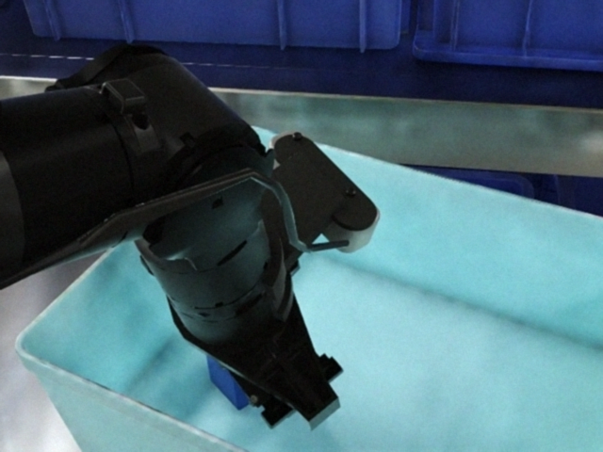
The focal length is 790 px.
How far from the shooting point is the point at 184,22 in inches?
26.51

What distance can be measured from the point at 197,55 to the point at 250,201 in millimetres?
395

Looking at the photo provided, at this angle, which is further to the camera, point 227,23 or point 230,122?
point 227,23

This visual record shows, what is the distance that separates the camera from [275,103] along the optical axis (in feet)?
2.04

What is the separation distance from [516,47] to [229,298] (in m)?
0.38

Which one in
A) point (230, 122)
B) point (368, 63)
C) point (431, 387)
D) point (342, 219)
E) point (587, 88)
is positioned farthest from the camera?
point (368, 63)

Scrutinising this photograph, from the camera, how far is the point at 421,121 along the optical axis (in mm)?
608

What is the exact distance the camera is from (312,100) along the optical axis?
2.013 ft

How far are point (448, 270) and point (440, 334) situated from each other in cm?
4.6

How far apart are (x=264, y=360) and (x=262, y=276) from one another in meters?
0.06

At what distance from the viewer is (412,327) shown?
554 mm

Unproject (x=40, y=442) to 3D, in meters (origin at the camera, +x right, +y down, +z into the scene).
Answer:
(-0.166, 0.137, 0.501)

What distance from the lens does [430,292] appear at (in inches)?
22.72

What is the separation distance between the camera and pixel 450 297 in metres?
0.57

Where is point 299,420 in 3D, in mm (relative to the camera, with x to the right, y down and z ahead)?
(-1, 123, 499)

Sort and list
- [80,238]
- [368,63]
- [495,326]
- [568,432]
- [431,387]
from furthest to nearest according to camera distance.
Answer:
[368,63] → [495,326] → [431,387] → [568,432] → [80,238]

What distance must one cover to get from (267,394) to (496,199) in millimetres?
201

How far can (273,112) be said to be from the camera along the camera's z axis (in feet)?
2.06

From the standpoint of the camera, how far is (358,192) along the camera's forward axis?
0.41 m

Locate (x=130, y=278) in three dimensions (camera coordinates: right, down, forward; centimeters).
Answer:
(-10.9, 3.3, 50.1)

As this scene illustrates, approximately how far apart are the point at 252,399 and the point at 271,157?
16.1cm

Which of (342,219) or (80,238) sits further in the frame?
(342,219)

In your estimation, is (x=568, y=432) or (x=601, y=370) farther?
(x=601, y=370)
